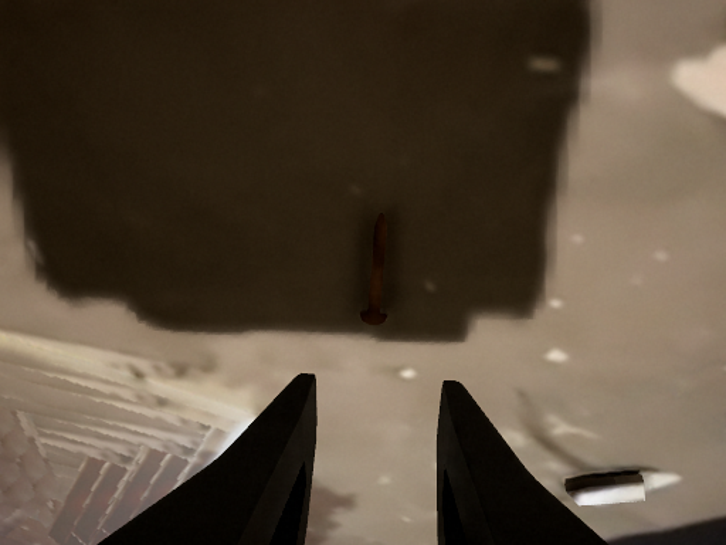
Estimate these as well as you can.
Work out how far the white chip is from the camera's viewpoint. [inches] Answer in JSON.
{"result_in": 6.5}

Along the viewing direction, how far away is the rusty nail? [inches] Answer in JSON.
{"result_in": 5.5}

How long is the white chip physically? [inches] Answer in JSON.
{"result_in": 0.7}

